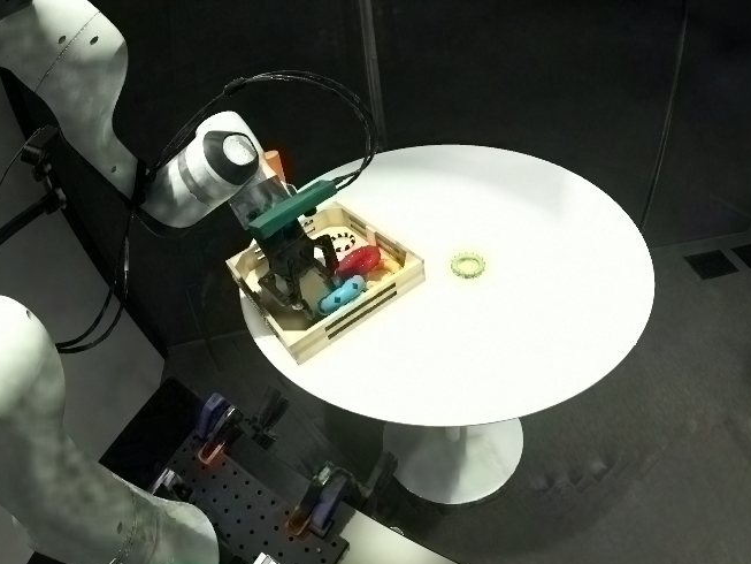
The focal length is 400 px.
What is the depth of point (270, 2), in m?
1.010
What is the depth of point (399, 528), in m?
1.380
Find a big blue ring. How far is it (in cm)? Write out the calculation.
Location: (331, 299)
Opposite edges: (318, 313), (364, 277)
Span in pixels = √((364 − 318)² + (313 − 277)²) = 58 px
Physical span ≈ 9.6 cm
Distance from the camera = focal length × physical span ÷ span in pixels = 400 × 9.6 ÷ 58 = 66.2 cm
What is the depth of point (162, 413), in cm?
55.6
